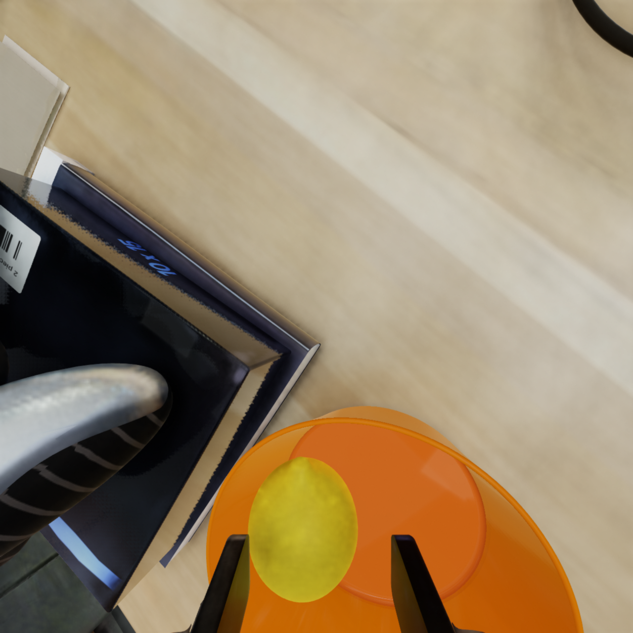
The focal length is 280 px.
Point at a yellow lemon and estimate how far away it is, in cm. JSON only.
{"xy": [309, 491], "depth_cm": 10.6}
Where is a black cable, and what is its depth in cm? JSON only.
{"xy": [592, 9], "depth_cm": 9.9}
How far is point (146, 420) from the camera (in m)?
0.086
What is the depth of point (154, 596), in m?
0.183
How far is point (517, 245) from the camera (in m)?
0.119
